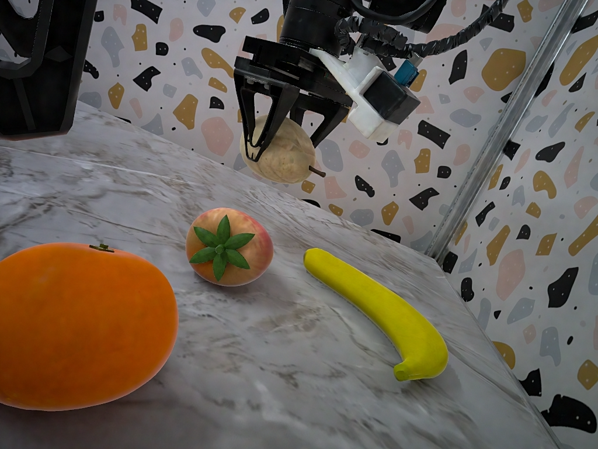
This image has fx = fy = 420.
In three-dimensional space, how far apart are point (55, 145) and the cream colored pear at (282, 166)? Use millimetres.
228 mm
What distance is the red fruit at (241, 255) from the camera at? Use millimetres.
268 mm
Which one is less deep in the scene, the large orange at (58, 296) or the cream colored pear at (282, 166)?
the large orange
